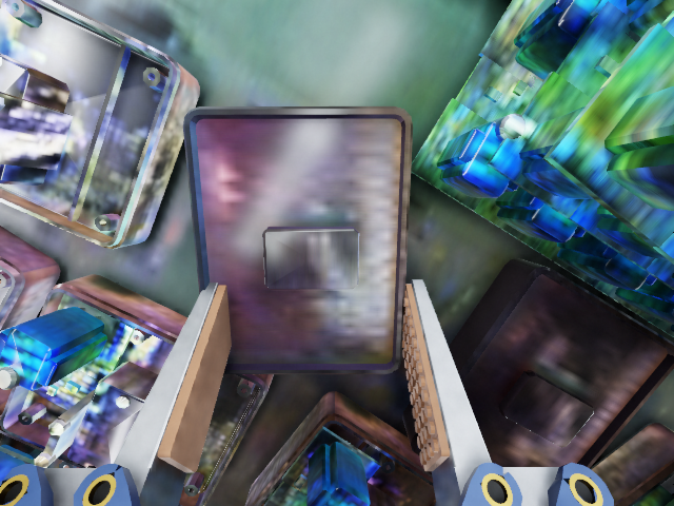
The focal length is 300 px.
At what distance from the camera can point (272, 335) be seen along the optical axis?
0.112 metres

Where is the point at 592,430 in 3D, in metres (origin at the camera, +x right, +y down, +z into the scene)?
(0.109, 0.076, 0.128)

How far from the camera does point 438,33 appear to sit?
117mm

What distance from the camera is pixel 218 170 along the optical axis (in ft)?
0.328

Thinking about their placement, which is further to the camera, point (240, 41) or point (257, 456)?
point (257, 456)

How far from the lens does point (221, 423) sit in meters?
0.133

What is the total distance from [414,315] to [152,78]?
0.123 meters

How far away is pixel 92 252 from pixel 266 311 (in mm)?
88

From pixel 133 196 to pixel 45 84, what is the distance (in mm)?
44

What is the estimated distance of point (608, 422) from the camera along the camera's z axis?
0.416ft

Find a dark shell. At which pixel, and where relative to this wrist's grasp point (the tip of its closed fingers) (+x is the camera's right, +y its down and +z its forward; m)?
(284, 230), offset (-0.009, -0.021, -0.021)

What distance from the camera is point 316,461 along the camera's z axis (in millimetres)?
116

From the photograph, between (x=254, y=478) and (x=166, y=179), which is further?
(x=254, y=478)

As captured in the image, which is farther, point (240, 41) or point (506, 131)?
point (240, 41)

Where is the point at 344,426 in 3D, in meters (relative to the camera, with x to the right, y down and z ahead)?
(0.003, 0.072, 0.124)

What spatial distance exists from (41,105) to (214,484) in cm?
15.9

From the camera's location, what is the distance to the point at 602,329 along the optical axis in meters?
0.120

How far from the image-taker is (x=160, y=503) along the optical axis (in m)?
0.073
